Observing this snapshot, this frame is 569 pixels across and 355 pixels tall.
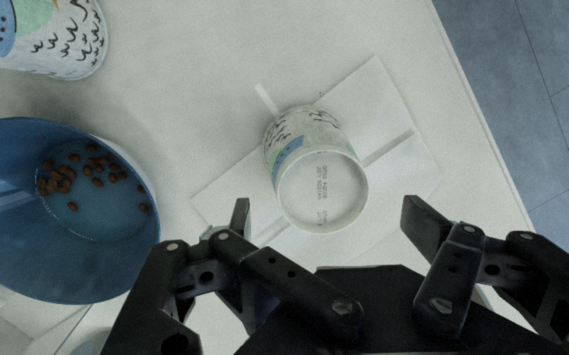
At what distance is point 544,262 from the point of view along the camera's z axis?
0.321 feet

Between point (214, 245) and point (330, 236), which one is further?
point (330, 236)

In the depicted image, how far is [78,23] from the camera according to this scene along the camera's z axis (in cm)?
22.0

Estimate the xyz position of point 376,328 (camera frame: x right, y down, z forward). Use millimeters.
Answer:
(24, 39, 73)

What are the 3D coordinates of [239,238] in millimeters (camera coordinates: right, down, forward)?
(-17, 24, 110)

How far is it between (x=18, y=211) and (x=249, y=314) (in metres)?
0.31

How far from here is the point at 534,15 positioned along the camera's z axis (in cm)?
103.7

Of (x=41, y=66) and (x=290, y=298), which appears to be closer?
(x=290, y=298)

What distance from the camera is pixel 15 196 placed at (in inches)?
10.87

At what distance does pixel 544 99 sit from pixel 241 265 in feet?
5.02

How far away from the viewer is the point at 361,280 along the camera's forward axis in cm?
9.2

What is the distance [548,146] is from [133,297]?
1634 mm

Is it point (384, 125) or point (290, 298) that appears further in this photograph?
point (384, 125)

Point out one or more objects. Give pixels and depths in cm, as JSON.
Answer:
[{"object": "blue bowl", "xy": [104, 267], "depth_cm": 29.3}]

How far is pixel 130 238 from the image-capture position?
0.31 m

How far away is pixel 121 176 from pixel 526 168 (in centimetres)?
155.2

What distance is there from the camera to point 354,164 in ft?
0.61

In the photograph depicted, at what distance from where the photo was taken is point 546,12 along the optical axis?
1035 millimetres
